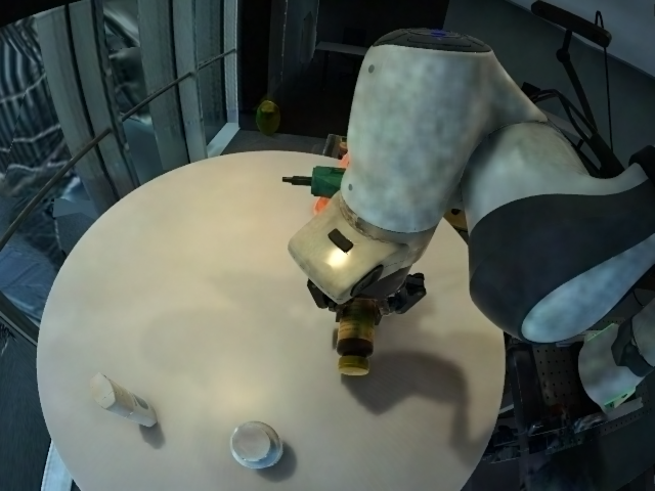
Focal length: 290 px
### Am I right that the spot at pixel x=395, y=123 is closer to the camera than the white container seen at x=144, y=410, or not? True or false?
true

### Say the depth of the spot at pixel x=440, y=364. (Unit: millimeters) Reply in plain English.
It's 410 mm away.

### What is the direct line distance between the spot at pixel x=412, y=434 and the white container seen at x=144, y=410 (millimeters)? Reply in plain English.
Around 359 mm, point to point.

### How distant is the spot at pixel x=395, y=123 from the spot at pixel x=329, y=150 (millimeters)? Reply in plain English.
About 2154 mm, straight-line.

### Which one is more distant from the lens: the spot at pixel x=549, y=205 or the spot at pixel x=412, y=434? Reply in plain English.
The spot at pixel x=412, y=434.

### The spot at pixel x=535, y=112 closer than 80 mm to the lens? True or false?
false

### Straight-line distance, the spot at pixel x=302, y=194 to the spot at pixel x=535, y=112 (millimeters)? Reply in plain English.
Roughly 551 mm.

### whether the spot at pixel x=302, y=194 is farther from the viewer than the spot at pixel x=329, y=150
True or false?
false

